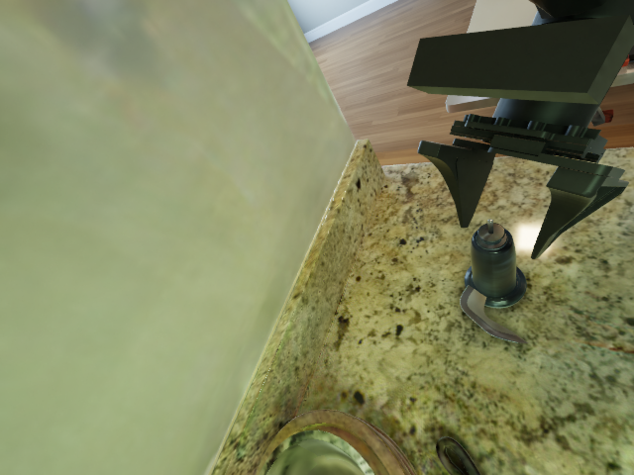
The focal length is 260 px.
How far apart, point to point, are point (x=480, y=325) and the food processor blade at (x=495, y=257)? 108 millimeters
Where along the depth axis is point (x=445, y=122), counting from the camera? 1786 millimeters
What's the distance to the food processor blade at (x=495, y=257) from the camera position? 257 millimeters
